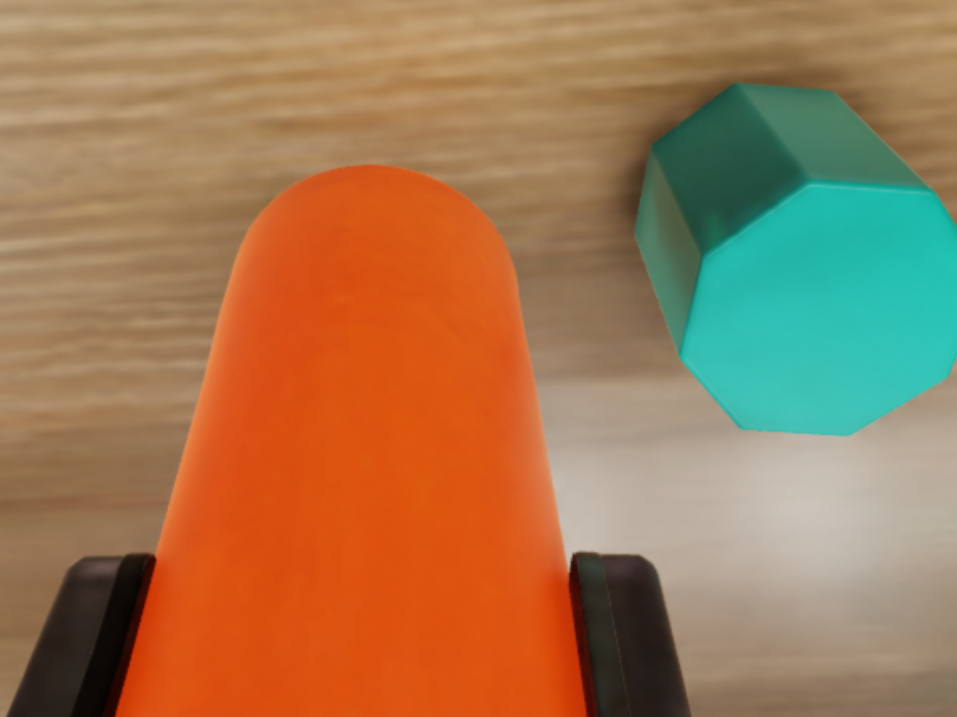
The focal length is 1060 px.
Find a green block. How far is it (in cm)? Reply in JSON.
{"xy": [855, 301], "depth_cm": 13.8}
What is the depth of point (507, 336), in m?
0.105
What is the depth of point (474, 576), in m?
0.071
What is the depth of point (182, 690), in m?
0.064
